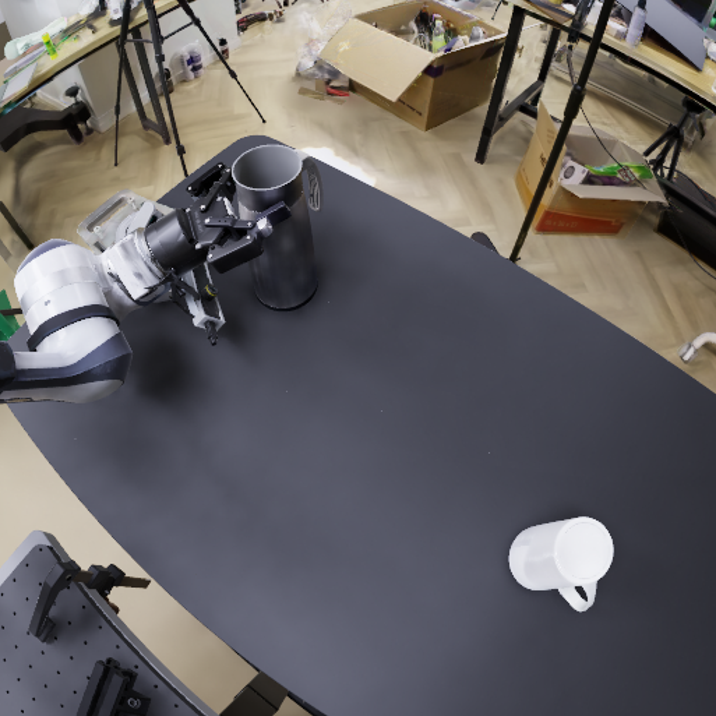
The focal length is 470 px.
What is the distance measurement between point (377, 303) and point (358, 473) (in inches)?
9.93

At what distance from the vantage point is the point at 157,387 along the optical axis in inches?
24.32

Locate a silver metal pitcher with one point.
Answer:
[271, 271]

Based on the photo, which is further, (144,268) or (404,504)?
(404,504)

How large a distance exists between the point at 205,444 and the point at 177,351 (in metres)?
0.148

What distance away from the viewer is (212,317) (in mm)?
567

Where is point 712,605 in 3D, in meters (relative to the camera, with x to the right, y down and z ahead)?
(0.500, 0.366, 0.476)

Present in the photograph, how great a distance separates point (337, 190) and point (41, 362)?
0.582 meters

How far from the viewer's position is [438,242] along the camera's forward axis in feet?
2.441

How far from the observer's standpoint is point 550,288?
0.709 metres

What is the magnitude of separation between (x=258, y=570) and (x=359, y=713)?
8.36 inches

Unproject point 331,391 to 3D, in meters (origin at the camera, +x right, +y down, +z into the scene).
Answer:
(-0.035, 0.044, 0.623)

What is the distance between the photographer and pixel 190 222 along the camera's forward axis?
51.8cm

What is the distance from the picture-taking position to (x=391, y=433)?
0.599 m

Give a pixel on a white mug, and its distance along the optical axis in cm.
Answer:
[570, 553], 41.3 cm

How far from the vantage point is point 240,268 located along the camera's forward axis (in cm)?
71.1

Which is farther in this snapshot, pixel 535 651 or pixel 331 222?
pixel 331 222

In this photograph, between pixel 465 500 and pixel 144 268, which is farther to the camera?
pixel 465 500

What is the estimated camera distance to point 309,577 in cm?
51.5
